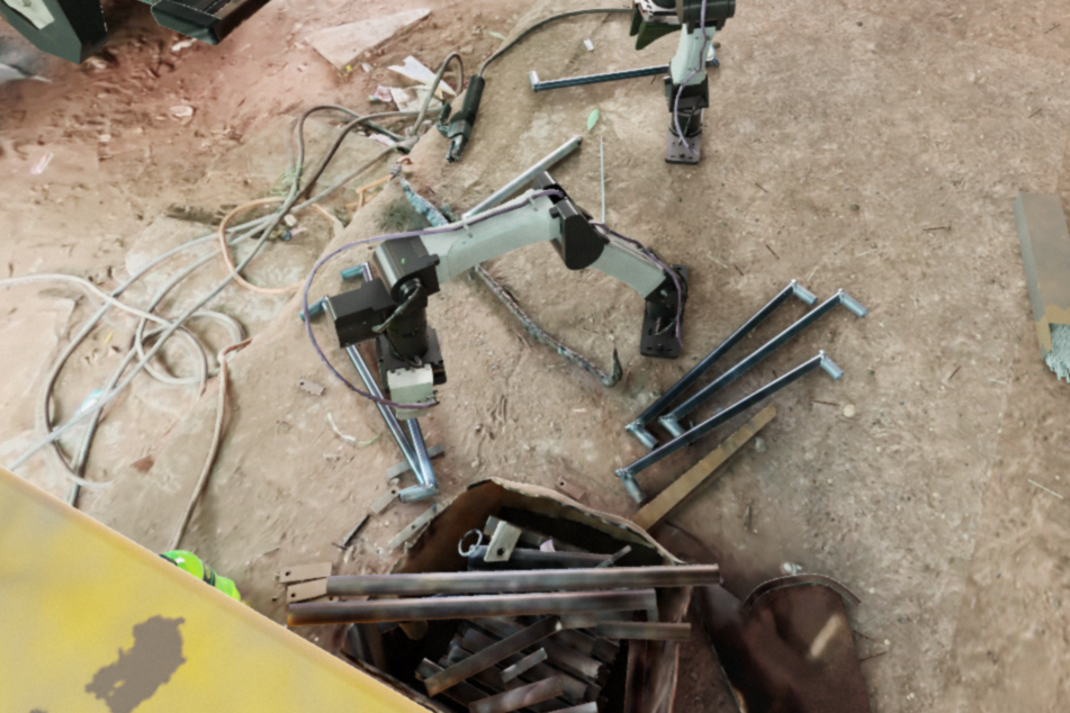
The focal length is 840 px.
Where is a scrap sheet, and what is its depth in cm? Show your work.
Pixel: (820, 696)
Opposite edges: (738, 704), (861, 673)
Span in pixels = sqrt((861 - 738)^2 + (704 - 673)^2) = 127 px
Real span: about 17.6 cm
Distance = focal length * real span / span in pixels = 840 * 17.6 / 127 = 116.4 cm
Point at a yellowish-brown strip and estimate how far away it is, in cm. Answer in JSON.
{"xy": [722, 451], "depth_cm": 134.8}
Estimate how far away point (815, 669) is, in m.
1.147
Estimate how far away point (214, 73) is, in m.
2.273
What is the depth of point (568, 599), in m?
1.063
